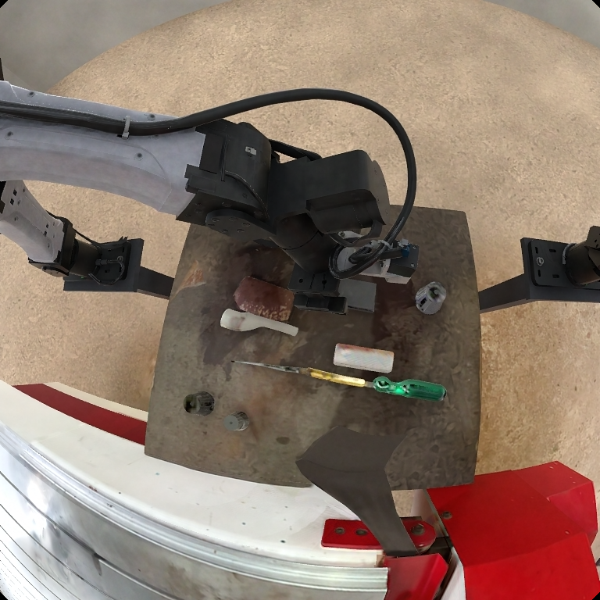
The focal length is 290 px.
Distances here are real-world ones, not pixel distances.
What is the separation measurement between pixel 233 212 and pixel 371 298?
34.8 centimetres

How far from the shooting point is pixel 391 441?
0.893 feet

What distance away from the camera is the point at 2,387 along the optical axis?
1.823 feet

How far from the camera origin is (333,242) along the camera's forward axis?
30.4 cm

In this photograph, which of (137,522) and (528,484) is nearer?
(137,522)

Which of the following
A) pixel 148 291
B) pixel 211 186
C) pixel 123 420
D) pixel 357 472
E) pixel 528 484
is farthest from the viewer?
pixel 123 420

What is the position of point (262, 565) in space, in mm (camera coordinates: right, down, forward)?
(-41, 285, 215)

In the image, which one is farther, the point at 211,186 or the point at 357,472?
the point at 357,472

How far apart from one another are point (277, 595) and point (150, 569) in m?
0.17

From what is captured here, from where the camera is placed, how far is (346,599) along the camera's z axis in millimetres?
180

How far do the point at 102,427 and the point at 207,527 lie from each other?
2.892 feet

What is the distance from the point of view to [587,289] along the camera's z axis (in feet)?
0.99

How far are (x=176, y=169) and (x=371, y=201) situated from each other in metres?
0.14

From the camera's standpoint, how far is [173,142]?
0.503 ft

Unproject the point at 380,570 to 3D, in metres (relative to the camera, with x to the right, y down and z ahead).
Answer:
(0.083, 0.282, 0.198)

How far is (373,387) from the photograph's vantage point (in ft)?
1.43

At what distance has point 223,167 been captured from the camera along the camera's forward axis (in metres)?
0.17
